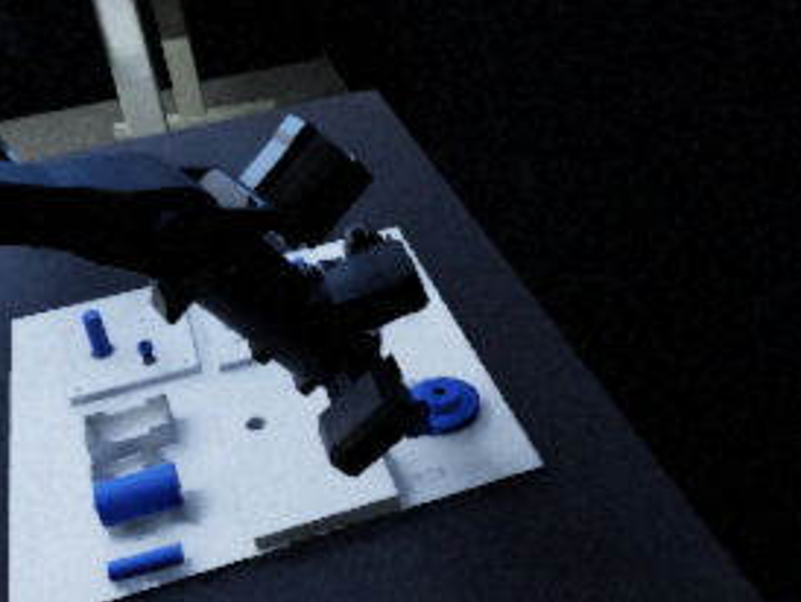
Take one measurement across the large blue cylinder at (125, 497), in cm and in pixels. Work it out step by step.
Real size ≈ 6.1 cm
Edges: (93, 507), (180, 482)
Size in the image = √((180 - 93)² + (507 - 482)²) = 91 px
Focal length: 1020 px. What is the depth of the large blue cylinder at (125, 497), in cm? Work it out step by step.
Depth = focal length × real size / size in the image = 1020 × 6.1 / 91 = 68.4 cm
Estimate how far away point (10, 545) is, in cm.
73.6
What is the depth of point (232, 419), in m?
0.810
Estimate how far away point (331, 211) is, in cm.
62.7
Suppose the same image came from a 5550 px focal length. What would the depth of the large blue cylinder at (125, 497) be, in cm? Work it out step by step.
Depth = focal length × real size / size in the image = 5550 × 6.1 / 91 = 372.0 cm
